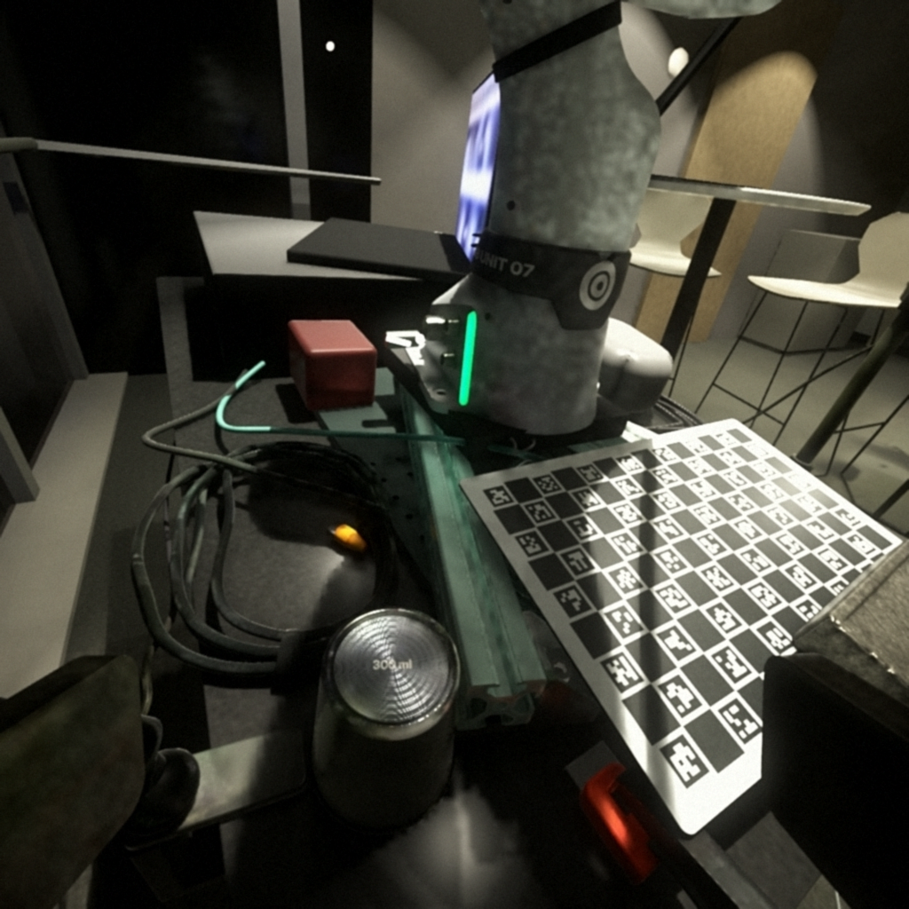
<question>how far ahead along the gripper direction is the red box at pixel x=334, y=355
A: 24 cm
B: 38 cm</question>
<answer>B</answer>
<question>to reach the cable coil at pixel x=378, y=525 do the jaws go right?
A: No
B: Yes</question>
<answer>A</answer>
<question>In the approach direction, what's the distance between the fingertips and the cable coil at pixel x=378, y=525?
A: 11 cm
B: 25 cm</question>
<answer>B</answer>
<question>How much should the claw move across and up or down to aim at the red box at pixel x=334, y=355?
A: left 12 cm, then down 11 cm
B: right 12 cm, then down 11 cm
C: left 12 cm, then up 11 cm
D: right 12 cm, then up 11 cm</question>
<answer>C</answer>
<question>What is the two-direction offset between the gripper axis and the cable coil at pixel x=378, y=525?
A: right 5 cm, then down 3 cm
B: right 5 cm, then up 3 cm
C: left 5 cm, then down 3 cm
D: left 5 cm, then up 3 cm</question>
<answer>C</answer>
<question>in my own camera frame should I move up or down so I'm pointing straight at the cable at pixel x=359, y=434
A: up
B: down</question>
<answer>A</answer>
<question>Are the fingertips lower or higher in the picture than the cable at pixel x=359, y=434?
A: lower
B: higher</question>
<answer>A</answer>
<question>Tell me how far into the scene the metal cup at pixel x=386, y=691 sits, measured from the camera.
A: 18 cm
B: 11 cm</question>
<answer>A</answer>
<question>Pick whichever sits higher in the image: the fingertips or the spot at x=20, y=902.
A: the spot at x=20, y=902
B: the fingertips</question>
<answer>B</answer>
